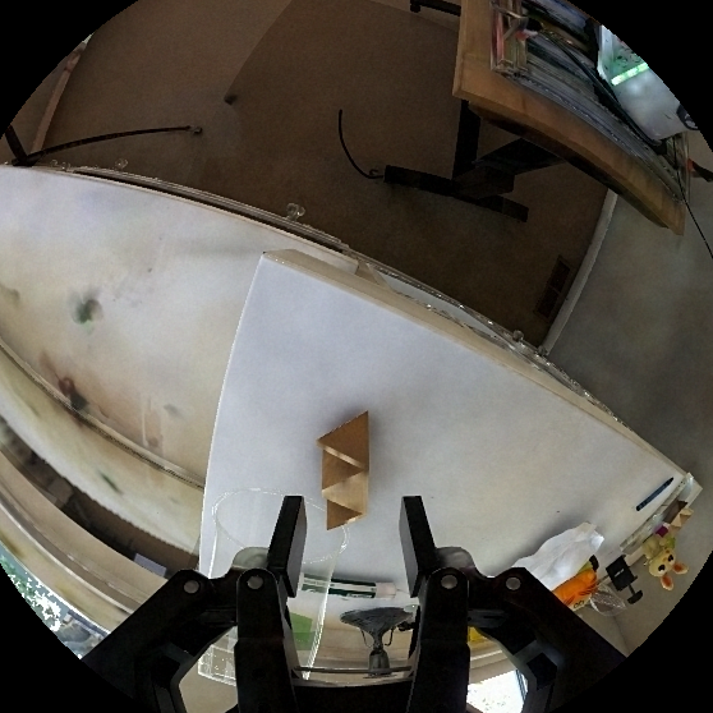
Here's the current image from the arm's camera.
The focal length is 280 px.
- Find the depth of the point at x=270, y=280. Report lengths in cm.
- roughly 10.1 centimeters
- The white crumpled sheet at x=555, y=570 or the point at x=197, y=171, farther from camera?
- the point at x=197, y=171
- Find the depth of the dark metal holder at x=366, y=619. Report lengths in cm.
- roughly 23.2 centimeters
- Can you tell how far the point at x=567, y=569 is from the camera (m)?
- roughly 0.202 meters
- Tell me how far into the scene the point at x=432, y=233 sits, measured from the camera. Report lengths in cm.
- roughly 107.0 centimeters
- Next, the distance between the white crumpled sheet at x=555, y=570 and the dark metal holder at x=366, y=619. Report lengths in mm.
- roughly 233 millimeters
